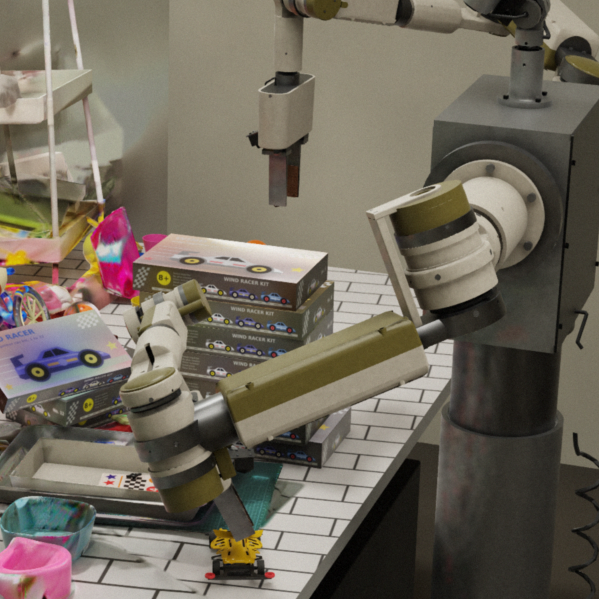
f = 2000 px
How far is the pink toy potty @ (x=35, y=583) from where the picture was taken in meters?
approx. 2.46 meters
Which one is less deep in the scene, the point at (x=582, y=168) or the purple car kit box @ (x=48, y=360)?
the point at (x=582, y=168)
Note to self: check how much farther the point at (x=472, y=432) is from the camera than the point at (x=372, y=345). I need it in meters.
approx. 0.43 meters
